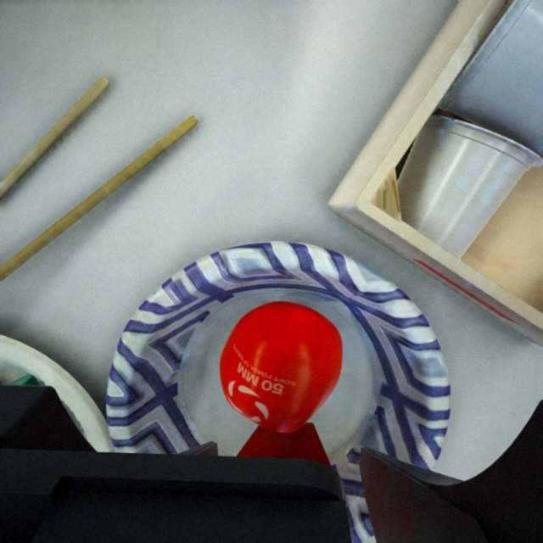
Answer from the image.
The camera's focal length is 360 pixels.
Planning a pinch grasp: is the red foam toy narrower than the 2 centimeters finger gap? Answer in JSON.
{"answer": false}
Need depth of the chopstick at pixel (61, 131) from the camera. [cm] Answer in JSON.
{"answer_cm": 16.8}
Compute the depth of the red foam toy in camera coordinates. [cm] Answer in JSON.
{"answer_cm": 14.5}
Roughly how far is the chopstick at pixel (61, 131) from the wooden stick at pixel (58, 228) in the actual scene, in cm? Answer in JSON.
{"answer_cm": 4.5}
